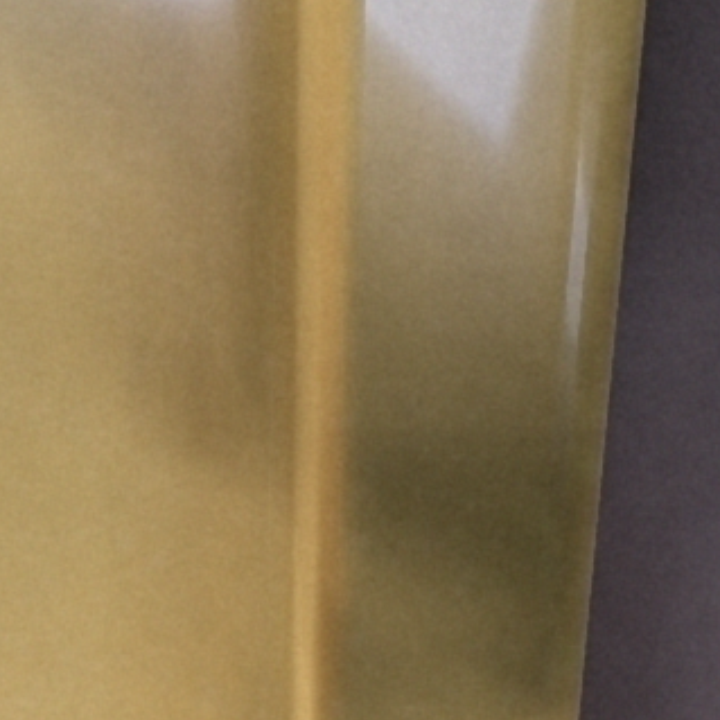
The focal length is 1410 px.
the surface at (23, 590) vs the surface at (64, 5) farther:
The surface at (23, 590)
greater camera distance (the surface at (373, 414), the surface at (682, 429)):
The surface at (682, 429)
line length the surface at (373, 414) to the surface at (682, 429):
4 cm
more distant: the surface at (642, 644) or the surface at (705, 28):
The surface at (642, 644)
